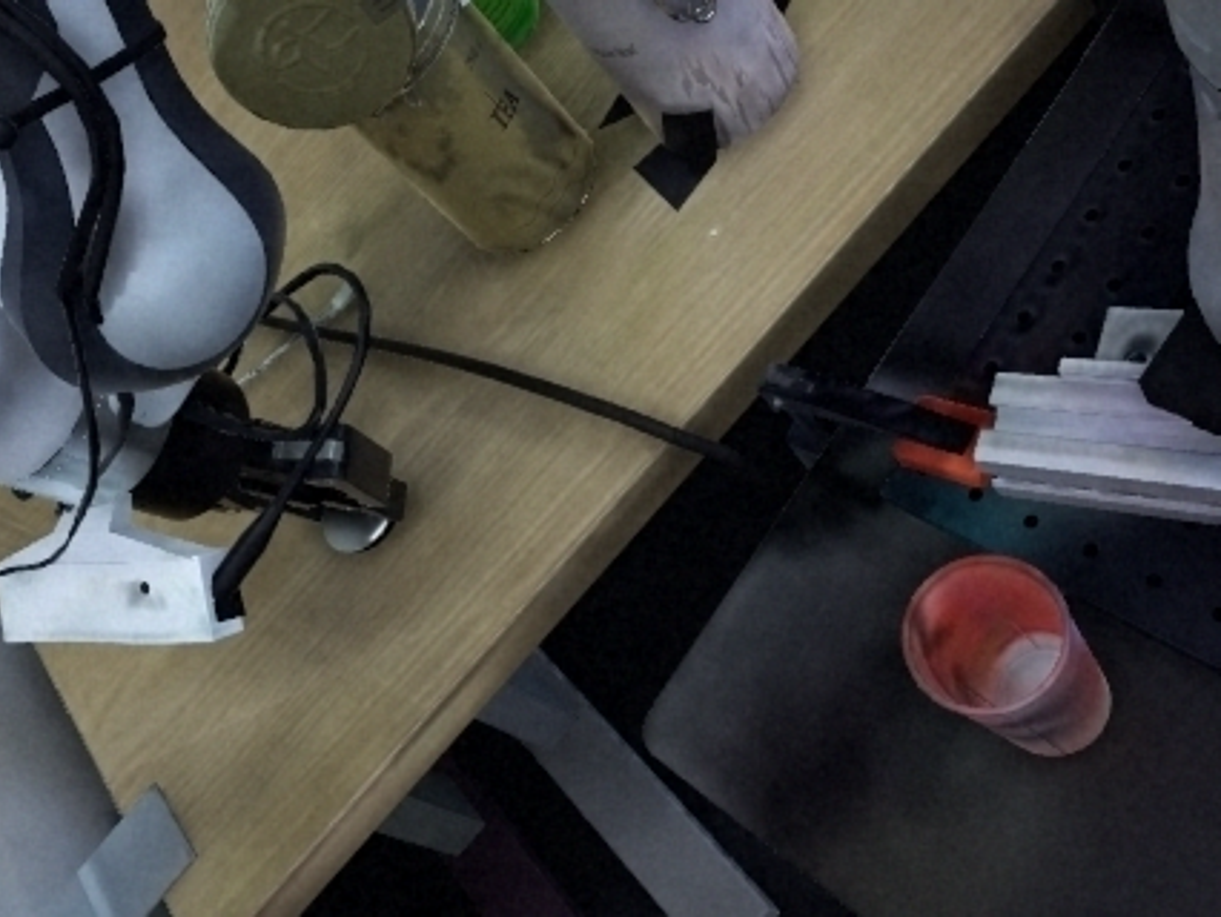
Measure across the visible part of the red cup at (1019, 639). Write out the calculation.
Real span ≈ 5.2 cm
Opposite edges: (977, 721), (1049, 582)
Span in the image = sqrt((1049 - 977)^2 + (721 - 582)^2) = 157 px
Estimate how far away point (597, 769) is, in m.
1.438
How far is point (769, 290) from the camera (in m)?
0.676
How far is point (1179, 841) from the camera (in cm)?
48.2
